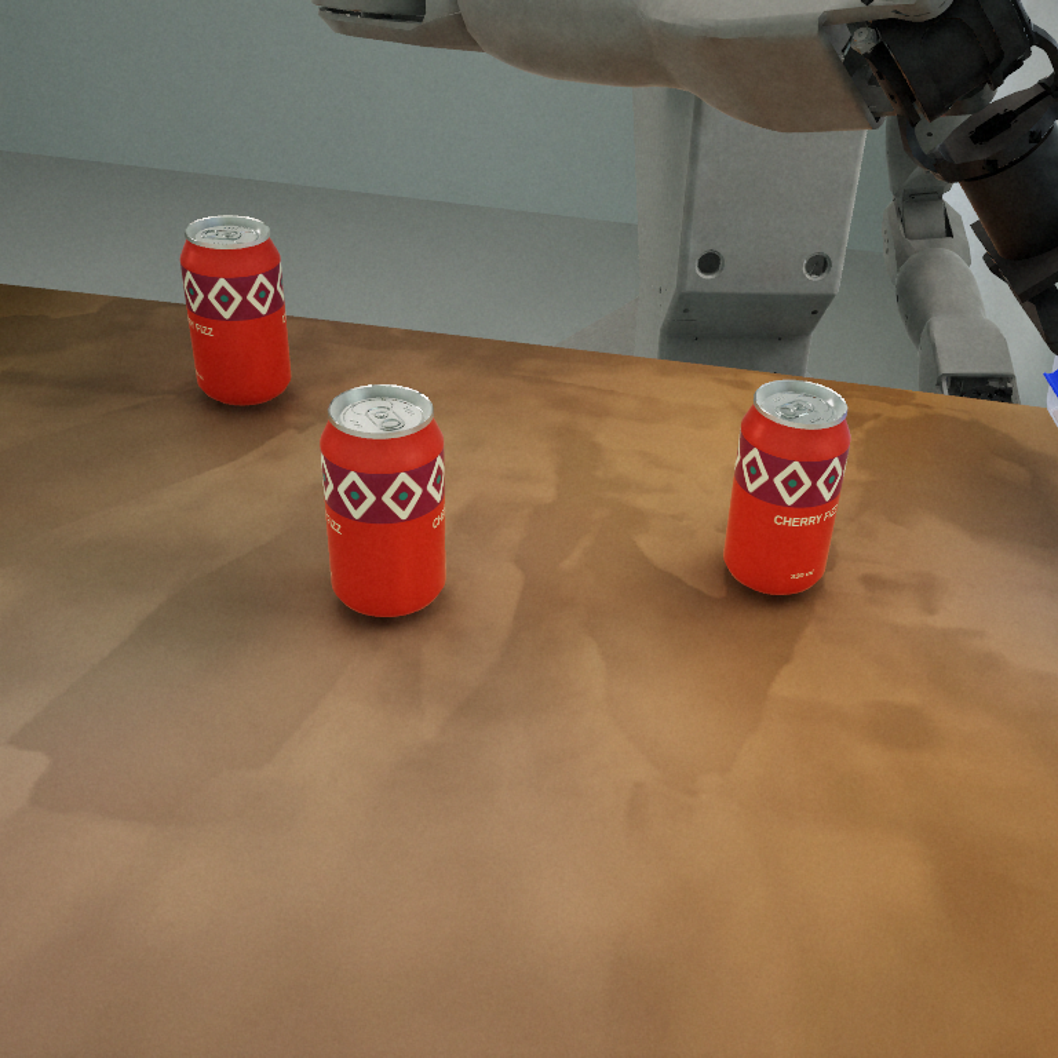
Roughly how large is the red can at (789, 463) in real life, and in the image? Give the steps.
Real size ≈ 13.0 cm
Edges: (763, 593), (806, 381)
Size in pixels = √((806 − 763)² + (593 − 381)²) = 216 px
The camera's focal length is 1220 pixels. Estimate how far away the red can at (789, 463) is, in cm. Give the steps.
Distance from the camera = focal length × real size / size in pixels = 1220 × 13.0 / 216 = 73.4 cm
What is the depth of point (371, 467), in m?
0.628
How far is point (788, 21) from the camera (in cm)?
60.1
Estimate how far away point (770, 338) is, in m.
1.426
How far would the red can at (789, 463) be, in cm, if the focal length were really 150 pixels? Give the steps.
Distance from the camera = focal length × real size / size in pixels = 150 × 13.0 / 216 = 9.0 cm
